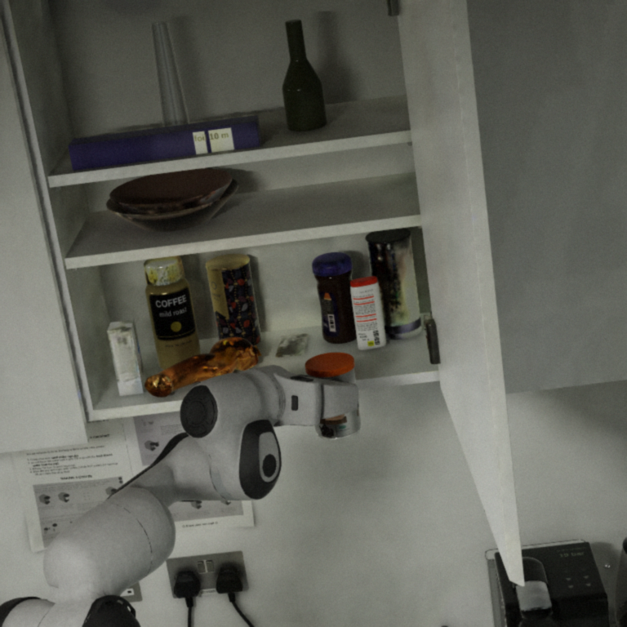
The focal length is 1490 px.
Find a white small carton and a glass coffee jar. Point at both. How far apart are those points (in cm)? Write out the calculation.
White small carton: at (125, 335), depth ≈ 240.5 cm
Glass coffee jar: at (168, 299), depth ≈ 246.3 cm
Difference across the image ≈ 8.7 cm
Depth difference = 246.3 - 240.5 = 5.8 cm
Straight-line distance = √(difference across the image² + depth difference²) = √(8.7² + 5.8²) = 10.5 cm
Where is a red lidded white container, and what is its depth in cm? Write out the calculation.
Pixel: (363, 321)
Edge pixels: (363, 277), (372, 348)
Size in the image = √((372 - 363)² + (348 - 277)²) = 72 px
Physical size ≈ 12.2 cm
Depth = focal length · physical size / size in the image = 1490 · 12.2 / 72 = 252.5 cm
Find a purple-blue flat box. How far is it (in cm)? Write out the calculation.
Pixel: (122, 149)
Edge pixels: (69, 155), (260, 130)
Size in the image = √((260 - 69)² + (155 - 130)²) = 193 px
Physical size ≈ 29.6 cm
Depth = focal length · physical size / size in the image = 1490 · 29.6 / 193 = 228.5 cm
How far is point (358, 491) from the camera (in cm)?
274.2
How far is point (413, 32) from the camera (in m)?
1.976
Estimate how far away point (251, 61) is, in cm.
246.0
